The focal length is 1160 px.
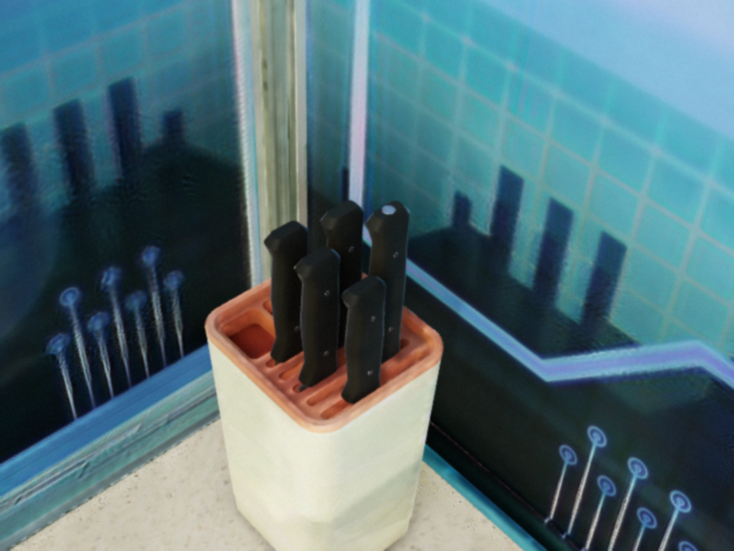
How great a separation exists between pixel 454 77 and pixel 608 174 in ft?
0.429

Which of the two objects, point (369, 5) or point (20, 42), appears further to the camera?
point (369, 5)

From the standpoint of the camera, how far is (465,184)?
809 millimetres

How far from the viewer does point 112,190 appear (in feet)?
2.861

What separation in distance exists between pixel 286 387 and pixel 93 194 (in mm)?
233

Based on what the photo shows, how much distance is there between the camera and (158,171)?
894 mm

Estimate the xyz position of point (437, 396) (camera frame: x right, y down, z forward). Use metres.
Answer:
(0.058, 0.100, 0.962)

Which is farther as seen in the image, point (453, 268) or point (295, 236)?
point (453, 268)

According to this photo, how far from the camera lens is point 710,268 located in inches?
26.47

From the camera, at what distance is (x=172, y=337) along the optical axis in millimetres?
1015

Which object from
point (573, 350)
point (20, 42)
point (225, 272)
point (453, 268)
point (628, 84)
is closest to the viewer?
point (628, 84)

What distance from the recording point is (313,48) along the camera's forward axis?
2.872ft

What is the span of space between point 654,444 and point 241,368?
0.281 m

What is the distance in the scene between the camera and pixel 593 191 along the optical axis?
0.717m

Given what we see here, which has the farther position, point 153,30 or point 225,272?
point 225,272

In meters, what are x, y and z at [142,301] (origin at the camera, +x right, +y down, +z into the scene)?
(-0.186, 0.022, 0.964)

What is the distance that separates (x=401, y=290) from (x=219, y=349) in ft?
0.431

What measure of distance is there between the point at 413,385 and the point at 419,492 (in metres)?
0.206

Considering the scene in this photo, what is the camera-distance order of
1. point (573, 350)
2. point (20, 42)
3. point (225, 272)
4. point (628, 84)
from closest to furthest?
point (628, 84), point (20, 42), point (573, 350), point (225, 272)

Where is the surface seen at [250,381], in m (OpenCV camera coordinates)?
(-0.075, 0.068, 0.746)

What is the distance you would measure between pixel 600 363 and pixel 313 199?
0.304 meters

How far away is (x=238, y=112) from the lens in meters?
0.918

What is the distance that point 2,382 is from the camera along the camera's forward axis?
35.55 inches
